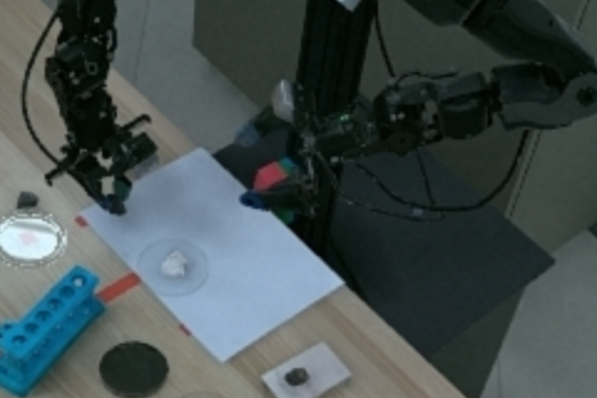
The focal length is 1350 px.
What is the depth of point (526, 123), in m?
1.576
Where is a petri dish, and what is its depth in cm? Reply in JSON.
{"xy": [128, 366], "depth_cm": 167.3}
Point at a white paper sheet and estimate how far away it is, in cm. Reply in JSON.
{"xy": [242, 309], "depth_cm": 175.2}
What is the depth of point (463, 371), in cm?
228.9
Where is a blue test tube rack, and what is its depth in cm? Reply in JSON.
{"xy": [63, 317], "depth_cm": 161.8}
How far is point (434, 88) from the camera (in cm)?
157.2
